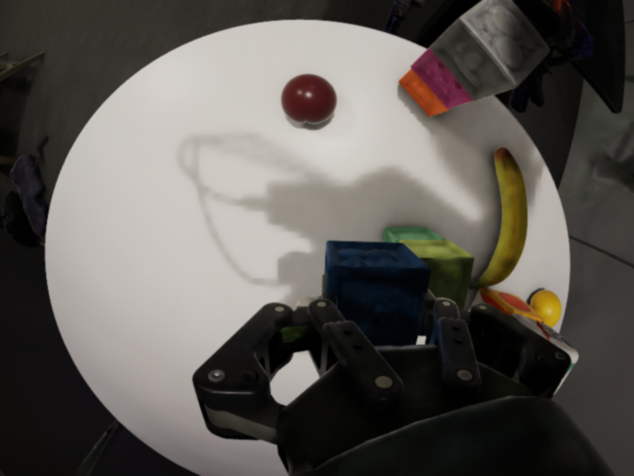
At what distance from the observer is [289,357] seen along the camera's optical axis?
117mm

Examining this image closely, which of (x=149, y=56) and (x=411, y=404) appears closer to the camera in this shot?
(x=411, y=404)

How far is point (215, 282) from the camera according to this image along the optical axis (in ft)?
1.09

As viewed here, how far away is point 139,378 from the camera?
396 mm

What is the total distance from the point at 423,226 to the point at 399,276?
0.633ft

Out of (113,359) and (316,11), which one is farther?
(316,11)

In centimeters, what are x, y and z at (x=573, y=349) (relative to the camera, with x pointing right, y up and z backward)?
(27.9, -12.2, -19.3)

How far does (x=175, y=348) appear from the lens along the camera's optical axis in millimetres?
368

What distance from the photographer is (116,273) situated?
33.5cm

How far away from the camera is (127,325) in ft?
1.18

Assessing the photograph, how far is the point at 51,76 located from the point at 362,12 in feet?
5.49

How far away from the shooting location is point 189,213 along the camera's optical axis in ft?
1.01

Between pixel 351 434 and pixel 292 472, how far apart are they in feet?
0.06

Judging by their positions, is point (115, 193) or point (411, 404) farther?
point (115, 193)

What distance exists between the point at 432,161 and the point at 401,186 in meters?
0.05

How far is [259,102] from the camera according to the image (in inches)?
10.77

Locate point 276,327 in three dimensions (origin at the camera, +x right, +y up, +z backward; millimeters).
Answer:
(-16, -36, -106)
